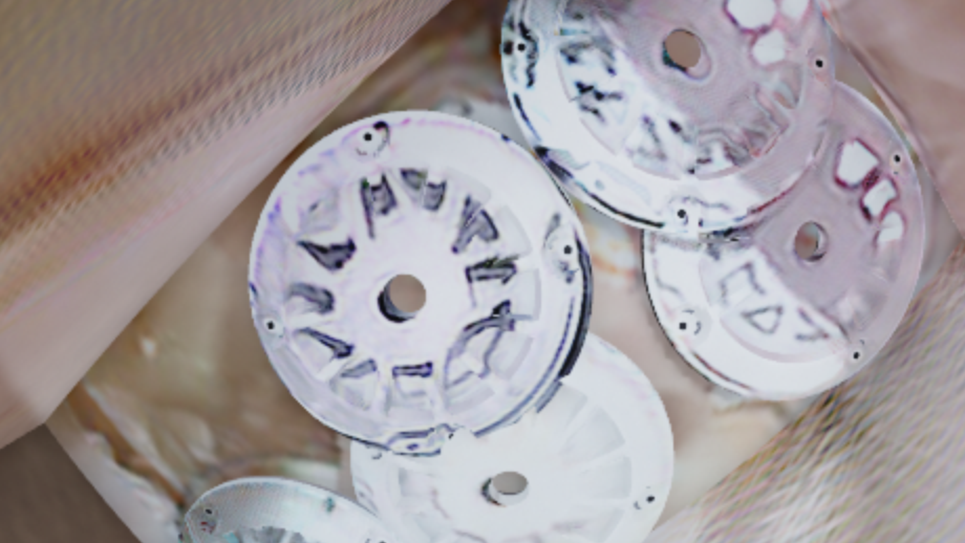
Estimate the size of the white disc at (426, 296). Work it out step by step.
True size ≈ 13.3 cm
Opposite edges: (353, 123), (485, 435)
Size in the image = sqrt((485 - 353)^2 + (435 - 123)^2) = 339 px
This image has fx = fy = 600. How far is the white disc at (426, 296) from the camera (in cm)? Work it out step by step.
Depth = focal length * true size / size in the image = 600 * 13.3 / 339 = 23.5 cm
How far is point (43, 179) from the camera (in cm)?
10.1
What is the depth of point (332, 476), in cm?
25.8
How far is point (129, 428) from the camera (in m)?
0.268
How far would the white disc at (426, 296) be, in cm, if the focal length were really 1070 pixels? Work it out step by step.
Depth = focal length * true size / size in the image = 1070 * 13.3 / 339 = 42.0 cm
